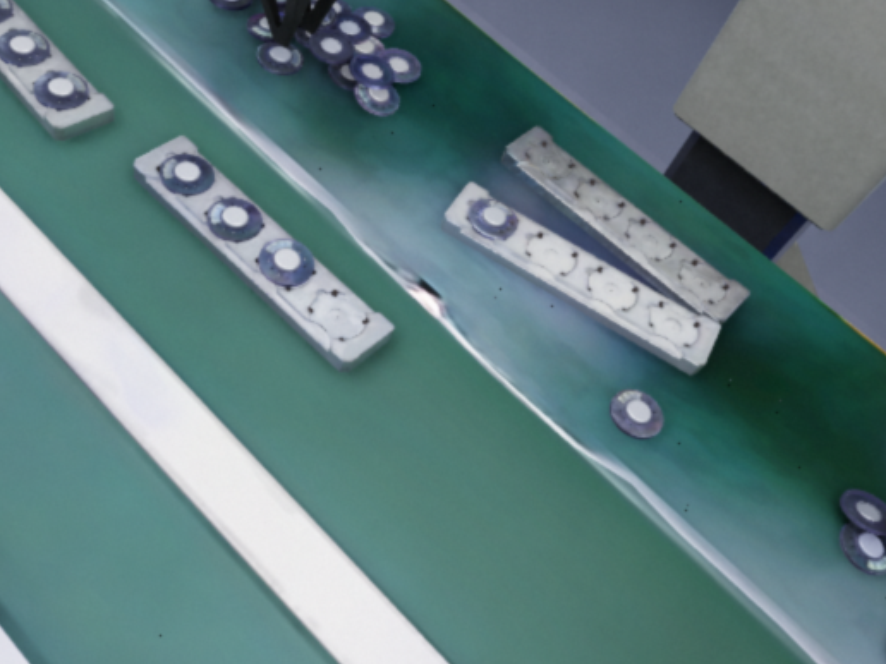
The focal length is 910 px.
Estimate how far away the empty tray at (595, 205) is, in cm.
69.1
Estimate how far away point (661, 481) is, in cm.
59.4
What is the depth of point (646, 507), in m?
0.582
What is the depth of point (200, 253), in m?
0.615
